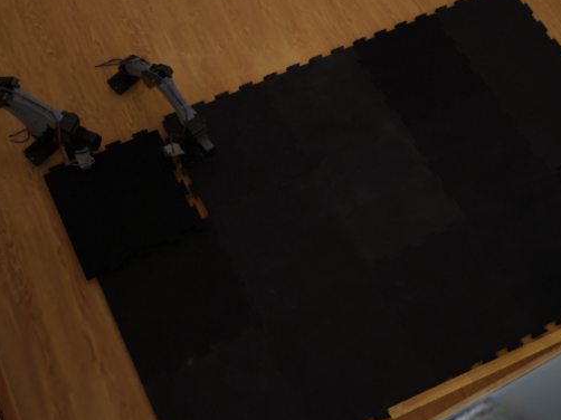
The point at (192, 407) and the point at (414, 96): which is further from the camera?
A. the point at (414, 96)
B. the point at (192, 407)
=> A
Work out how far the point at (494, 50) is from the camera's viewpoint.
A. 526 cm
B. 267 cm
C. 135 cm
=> B
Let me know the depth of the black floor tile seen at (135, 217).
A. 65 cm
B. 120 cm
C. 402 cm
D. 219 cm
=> D
